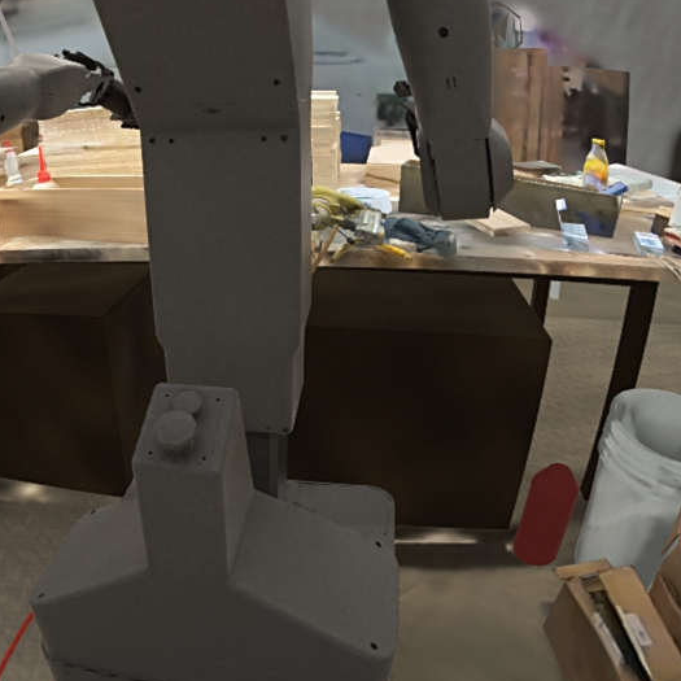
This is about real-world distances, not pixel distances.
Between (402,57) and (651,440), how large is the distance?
106.3 cm

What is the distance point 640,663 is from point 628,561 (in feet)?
0.857

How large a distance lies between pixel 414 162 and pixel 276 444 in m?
0.860

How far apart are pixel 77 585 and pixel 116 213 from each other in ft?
2.145

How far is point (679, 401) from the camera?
1.223m

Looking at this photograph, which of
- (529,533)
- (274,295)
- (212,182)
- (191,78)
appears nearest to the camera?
(191,78)

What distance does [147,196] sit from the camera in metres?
0.664

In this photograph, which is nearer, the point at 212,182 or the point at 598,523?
the point at 212,182

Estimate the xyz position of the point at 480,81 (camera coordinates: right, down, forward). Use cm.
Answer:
(15.1, -26.0, 57.5)

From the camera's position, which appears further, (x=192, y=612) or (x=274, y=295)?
(x=274, y=295)

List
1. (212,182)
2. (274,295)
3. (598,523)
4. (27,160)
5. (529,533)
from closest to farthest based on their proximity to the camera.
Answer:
(212,182) < (274,295) < (598,523) < (529,533) < (27,160)

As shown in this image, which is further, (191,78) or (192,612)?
(192,612)

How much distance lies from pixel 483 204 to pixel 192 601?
1.751ft

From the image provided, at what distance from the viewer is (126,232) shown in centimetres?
102.6

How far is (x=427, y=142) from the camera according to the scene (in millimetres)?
631

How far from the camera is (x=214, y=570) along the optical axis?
0.588 meters

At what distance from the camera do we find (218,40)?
1.727 ft

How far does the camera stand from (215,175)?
65.2cm

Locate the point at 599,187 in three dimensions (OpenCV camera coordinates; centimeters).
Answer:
(63.9, -36.0, 136.2)

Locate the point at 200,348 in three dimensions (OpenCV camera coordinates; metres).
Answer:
(-0.173, 0.010, 0.740)

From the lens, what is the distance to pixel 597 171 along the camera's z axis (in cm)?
134.9

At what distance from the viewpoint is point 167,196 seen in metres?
0.663

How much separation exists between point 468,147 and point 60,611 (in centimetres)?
71.9
